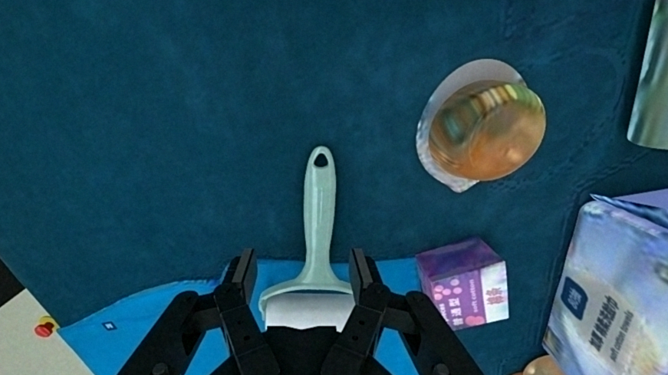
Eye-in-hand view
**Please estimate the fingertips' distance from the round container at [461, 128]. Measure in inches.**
About 5.7 inches.

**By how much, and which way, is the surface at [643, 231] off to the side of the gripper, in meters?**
Right by 0.257 meters.

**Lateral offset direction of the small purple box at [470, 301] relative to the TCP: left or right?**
Right.

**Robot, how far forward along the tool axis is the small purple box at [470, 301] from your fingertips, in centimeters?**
About 4.4 centimeters.

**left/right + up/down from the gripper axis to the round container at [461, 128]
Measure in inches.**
Right by 4.4 inches and up by 3.0 inches.

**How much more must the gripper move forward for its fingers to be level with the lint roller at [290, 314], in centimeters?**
About 5.1 centimeters.

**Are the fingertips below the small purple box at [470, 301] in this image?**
No.

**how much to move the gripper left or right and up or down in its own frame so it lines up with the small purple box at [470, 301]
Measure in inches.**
Right by 6.1 inches and down by 3.0 inches.

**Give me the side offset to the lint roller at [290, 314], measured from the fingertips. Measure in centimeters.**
Left by 1.4 centimeters.

